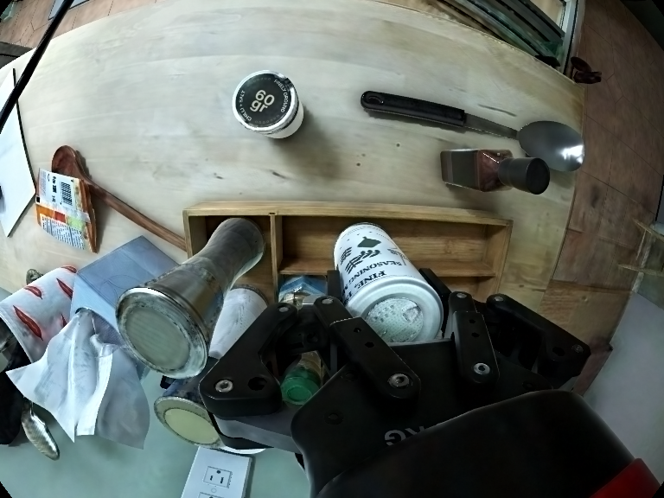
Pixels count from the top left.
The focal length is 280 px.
The wooden spoon near [60, 162] appears at a camera distance of 26.7 centimeters.
The estimated depth of the brown bottle near [469, 169] from the camera is 23.2 centimeters.
The distance from the camera to the dark pepper grinder near [186, 303] is 13.5 centimeters.
